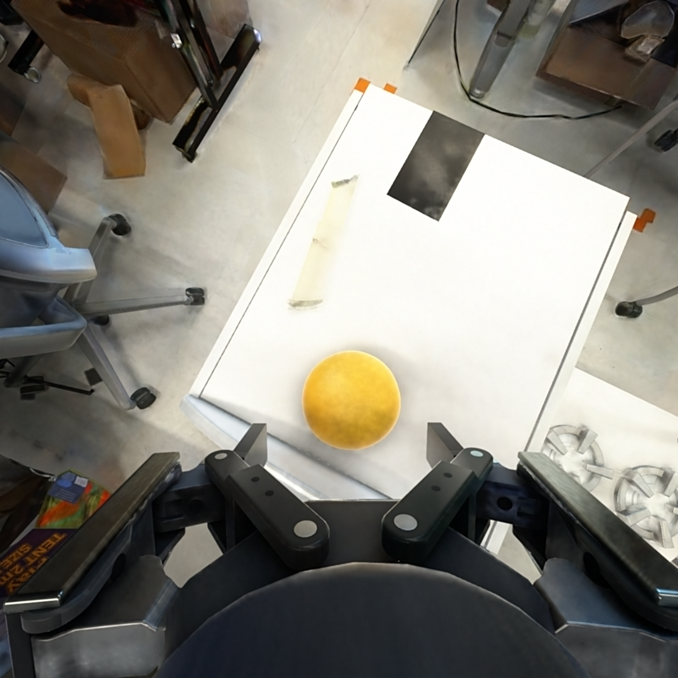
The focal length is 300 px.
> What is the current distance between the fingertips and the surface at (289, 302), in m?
0.112 m
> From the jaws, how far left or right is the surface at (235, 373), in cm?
8.4 cm left
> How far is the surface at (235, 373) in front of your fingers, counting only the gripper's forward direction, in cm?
6.0 cm
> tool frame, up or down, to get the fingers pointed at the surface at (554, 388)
up
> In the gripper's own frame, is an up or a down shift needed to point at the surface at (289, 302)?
up
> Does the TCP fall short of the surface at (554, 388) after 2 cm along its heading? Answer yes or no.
yes
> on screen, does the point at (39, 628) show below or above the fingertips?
below
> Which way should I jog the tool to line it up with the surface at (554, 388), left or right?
right
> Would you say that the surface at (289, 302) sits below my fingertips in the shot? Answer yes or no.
no
